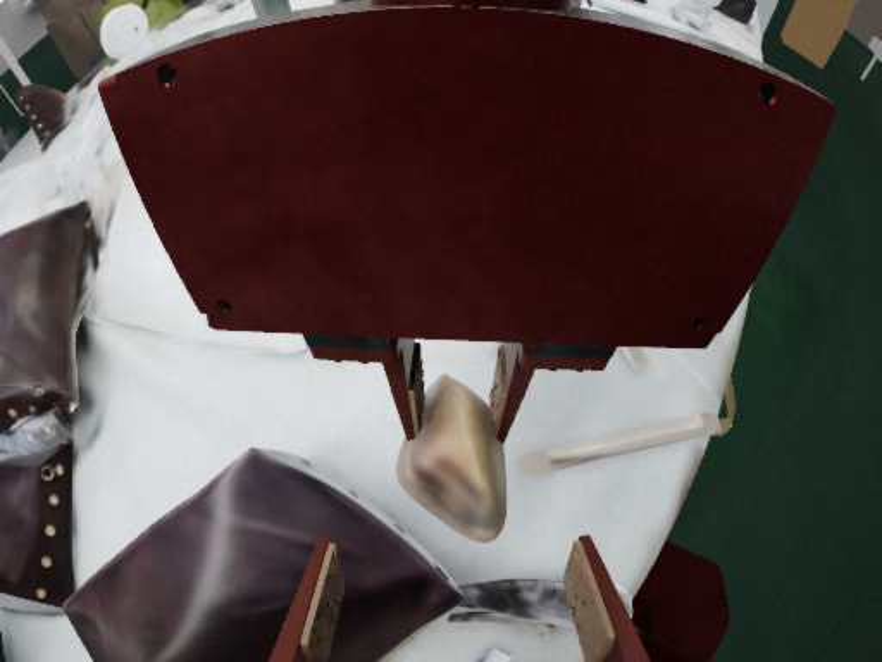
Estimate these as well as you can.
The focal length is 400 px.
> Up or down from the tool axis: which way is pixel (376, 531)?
down
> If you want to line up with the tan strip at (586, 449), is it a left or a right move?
right
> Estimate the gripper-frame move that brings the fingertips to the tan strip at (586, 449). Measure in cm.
12.8 to the right, 9.4 down, 20.6 forward
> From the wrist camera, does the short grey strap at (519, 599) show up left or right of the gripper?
right
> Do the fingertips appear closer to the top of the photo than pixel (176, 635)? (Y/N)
Y
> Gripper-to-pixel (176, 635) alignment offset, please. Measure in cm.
18.3 to the left, 14.0 down
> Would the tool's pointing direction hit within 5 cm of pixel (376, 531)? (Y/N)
N
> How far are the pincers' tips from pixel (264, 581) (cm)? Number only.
17.0
